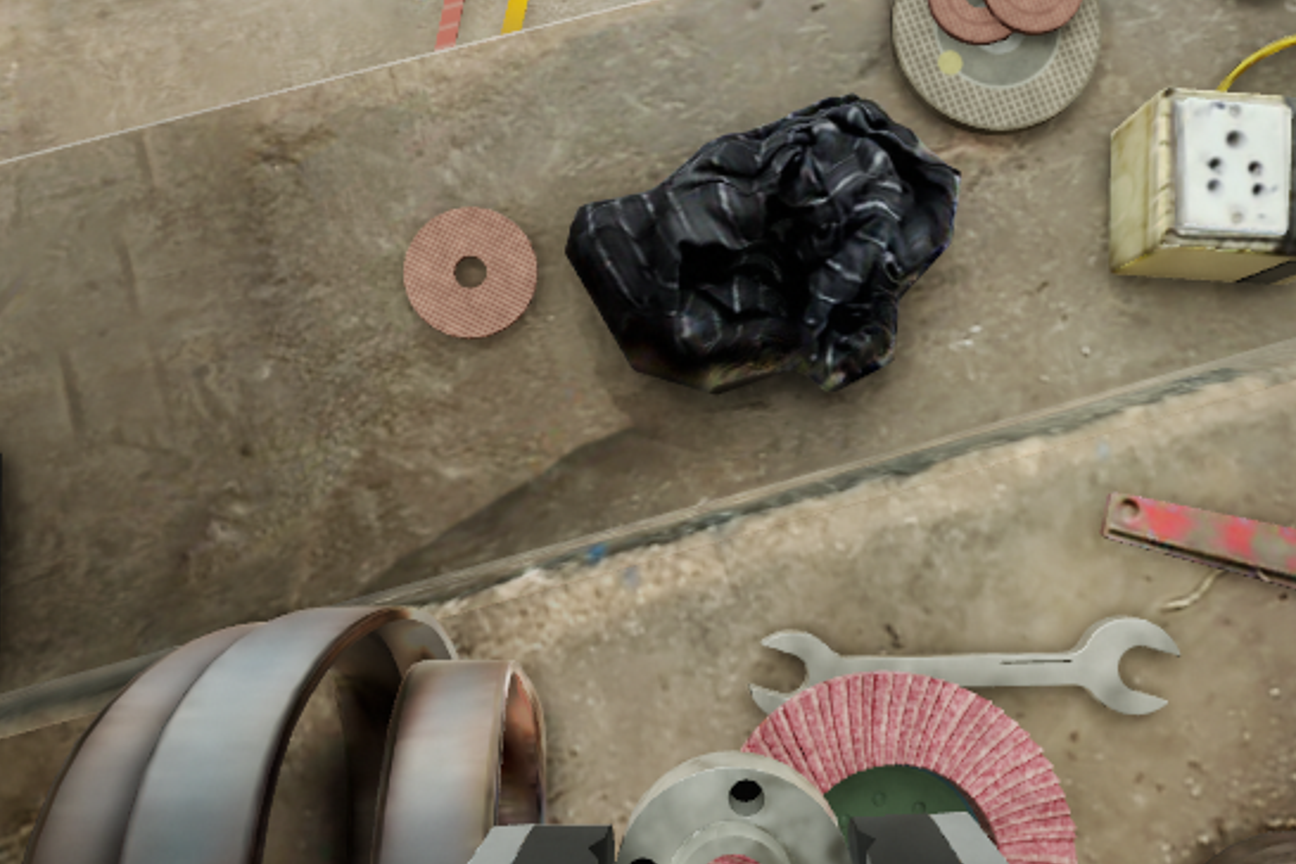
Question: The dark striped rag length?
(A) 86 mm (B) 46 mm (C) 24 mm (D) 161 mm
Answer: D

Question: Range to the dark striped rag?
(A) 268 mm (B) 168 mm (C) 429 mm
Answer: A

Question: What distance is the light grey metal disc at column 670, row 839 from the camera at?
(A) 79 mm (B) 159 mm (C) 39 mm (D) 19 mm
Answer: A

Question: Planning a pinch grasp on the reddish cutting disc at column 511, row 271: how wide is it?
(A) 15 mm (B) 31 mm (C) 64 mm
Answer: C

Question: Can you estimate how wide the dark striped rag actually is?
(A) 249 mm (B) 114 mm
Answer: B

Question: What depth does the camera see the bent steel strip at column 188, row 817 at?
(A) 130 mm (B) 314 mm (C) 202 mm
Answer: A

